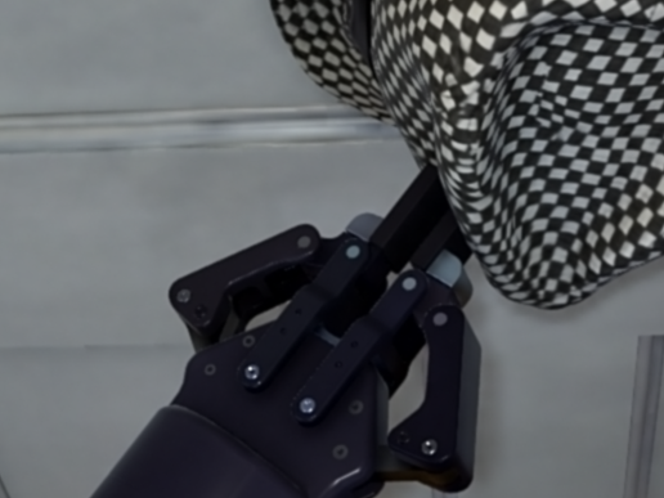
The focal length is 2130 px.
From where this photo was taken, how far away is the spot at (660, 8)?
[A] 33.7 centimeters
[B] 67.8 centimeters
B
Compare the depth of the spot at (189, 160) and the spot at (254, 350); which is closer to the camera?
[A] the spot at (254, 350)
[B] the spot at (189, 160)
A
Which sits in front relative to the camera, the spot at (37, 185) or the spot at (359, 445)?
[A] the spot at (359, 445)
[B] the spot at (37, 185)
A
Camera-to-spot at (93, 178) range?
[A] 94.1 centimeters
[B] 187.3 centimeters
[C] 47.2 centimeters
A
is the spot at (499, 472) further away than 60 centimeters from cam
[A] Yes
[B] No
A
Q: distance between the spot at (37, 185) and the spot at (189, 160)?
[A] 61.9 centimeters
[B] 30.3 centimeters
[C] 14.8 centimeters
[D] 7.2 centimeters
D
